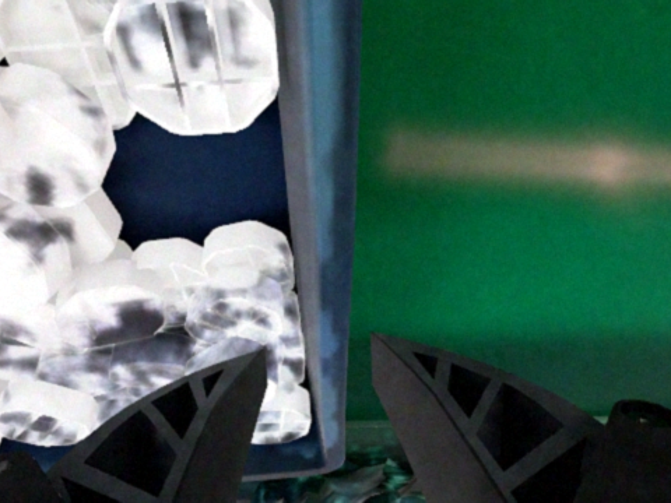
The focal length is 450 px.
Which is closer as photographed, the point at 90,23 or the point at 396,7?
the point at 90,23

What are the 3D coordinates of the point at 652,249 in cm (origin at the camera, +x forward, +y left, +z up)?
(27.3, -18.0, 0.1)

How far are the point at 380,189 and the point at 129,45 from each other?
12.7cm

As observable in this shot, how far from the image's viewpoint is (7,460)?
0.057 metres

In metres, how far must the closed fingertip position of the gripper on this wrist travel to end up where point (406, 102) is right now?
0.118

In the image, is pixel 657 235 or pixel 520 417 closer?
pixel 520 417

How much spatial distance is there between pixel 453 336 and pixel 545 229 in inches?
3.92

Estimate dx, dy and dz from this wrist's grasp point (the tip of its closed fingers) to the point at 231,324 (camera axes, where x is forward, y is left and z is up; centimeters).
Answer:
(9.1, 4.5, -0.5)

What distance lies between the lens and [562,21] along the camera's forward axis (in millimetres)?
174

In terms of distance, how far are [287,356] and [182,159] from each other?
0.443 ft

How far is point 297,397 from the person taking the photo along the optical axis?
247 mm

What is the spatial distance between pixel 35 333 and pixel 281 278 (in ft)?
0.377

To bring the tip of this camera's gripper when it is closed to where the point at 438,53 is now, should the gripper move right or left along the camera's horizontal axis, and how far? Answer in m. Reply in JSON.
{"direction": "right", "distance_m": 0.044}

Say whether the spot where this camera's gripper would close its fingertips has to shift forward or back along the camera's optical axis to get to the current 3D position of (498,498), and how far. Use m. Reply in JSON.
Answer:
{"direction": "back", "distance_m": 0.063}

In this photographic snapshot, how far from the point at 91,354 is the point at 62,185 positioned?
109mm

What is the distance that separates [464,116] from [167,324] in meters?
0.175

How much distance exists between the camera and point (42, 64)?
0.455 ft

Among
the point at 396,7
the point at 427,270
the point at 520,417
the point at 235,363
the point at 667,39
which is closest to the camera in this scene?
the point at 520,417

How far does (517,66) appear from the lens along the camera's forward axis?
18.4 cm

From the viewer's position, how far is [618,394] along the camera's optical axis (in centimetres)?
40.6

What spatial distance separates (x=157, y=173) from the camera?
186 mm

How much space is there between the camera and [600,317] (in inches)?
12.52

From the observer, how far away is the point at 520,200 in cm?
23.4

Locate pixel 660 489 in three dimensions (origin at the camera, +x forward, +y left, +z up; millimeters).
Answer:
(49, -33, -25)

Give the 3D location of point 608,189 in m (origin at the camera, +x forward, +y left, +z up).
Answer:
(0.236, -0.135, 0.031)

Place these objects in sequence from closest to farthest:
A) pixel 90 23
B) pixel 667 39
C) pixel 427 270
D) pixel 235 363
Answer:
pixel 235 363, pixel 90 23, pixel 667 39, pixel 427 270

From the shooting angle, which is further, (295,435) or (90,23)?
(295,435)
